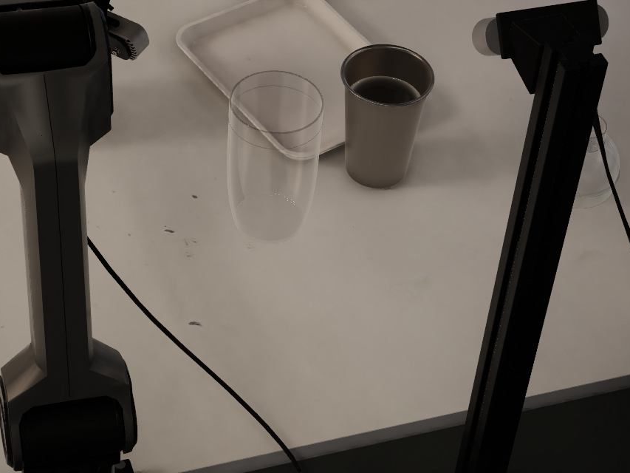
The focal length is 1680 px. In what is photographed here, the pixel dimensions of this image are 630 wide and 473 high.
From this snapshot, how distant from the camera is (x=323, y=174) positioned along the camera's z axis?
1.683 metres

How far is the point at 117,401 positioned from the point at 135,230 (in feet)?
1.282

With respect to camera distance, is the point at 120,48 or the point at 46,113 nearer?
the point at 46,113

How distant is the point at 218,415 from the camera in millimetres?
1464

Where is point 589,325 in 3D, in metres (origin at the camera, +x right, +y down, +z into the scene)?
(0.255, 0.083, 1.566)

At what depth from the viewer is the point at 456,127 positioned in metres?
1.745

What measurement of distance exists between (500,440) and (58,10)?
48.6 cm

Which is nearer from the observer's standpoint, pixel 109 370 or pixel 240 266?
pixel 109 370

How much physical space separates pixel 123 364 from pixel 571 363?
1.551 ft

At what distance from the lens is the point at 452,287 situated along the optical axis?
1.587 m

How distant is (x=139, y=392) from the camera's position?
1476 mm

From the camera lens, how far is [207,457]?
1.432m

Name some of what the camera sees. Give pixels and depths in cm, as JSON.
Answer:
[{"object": "clear cup", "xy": [258, 110], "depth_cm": 158.1}, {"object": "metal cup", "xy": [374, 95], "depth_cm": 163.6}]

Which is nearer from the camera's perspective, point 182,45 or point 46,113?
point 46,113

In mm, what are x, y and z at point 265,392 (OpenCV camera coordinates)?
(-44, 138, 1485)

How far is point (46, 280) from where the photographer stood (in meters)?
1.165

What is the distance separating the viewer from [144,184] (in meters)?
1.656

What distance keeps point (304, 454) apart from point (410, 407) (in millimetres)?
104
